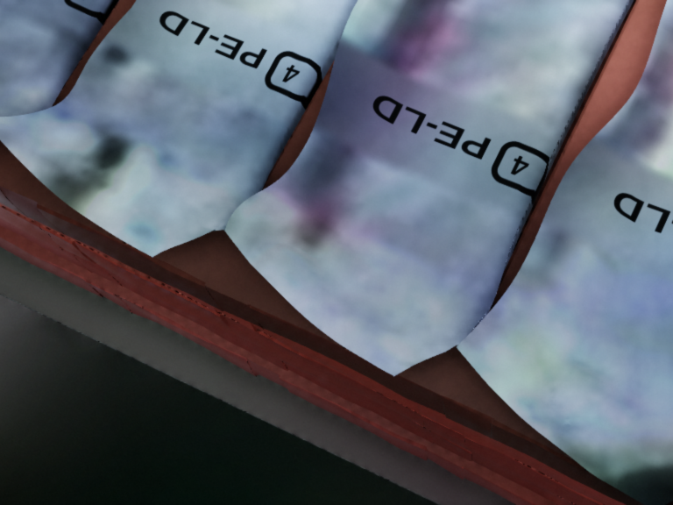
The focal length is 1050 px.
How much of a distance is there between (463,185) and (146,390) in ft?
0.619

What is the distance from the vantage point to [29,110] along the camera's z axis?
33.1cm

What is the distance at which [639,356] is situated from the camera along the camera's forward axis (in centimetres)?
28.3

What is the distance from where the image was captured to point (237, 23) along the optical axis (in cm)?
33.6

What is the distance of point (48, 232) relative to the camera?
381 mm

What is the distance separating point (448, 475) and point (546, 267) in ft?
0.471

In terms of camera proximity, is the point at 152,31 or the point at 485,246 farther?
the point at 152,31

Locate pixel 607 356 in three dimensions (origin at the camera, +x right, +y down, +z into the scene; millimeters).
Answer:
(73, 28, 282)

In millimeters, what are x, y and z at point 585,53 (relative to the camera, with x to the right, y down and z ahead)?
(75, -60, 317)

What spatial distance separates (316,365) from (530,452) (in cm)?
8.4

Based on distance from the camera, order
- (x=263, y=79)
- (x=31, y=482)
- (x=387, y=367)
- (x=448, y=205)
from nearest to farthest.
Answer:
(x=387, y=367) < (x=448, y=205) < (x=263, y=79) < (x=31, y=482)

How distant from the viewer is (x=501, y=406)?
0.286m

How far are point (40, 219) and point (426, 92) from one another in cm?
13.2

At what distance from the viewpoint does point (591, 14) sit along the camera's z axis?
0.322 metres

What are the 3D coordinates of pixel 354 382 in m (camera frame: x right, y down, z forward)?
(0.006, 0.043, 0.349)

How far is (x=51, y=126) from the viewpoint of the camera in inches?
12.47

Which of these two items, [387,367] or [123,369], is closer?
[387,367]

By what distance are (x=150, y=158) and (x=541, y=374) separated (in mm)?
132

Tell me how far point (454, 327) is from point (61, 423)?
214 millimetres

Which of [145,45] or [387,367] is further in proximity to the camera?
[145,45]

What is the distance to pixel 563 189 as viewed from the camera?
0.296m

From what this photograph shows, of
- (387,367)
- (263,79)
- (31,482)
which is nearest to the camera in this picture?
(387,367)

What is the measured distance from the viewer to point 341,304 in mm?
290
